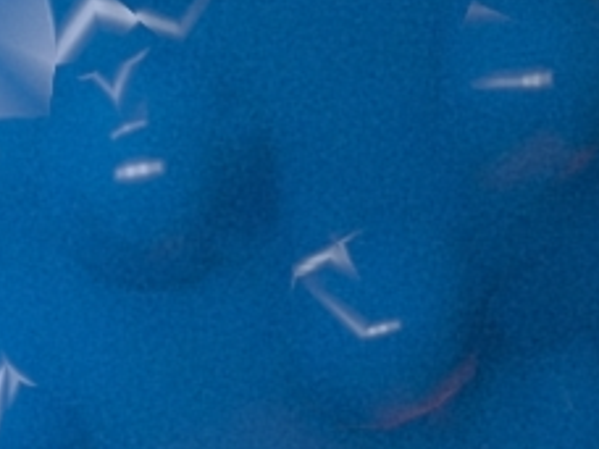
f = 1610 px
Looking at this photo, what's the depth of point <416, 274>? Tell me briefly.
Roughly 5.1cm from the viewpoint.

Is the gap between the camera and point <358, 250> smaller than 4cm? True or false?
False

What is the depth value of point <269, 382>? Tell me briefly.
Approximately 5.3cm.

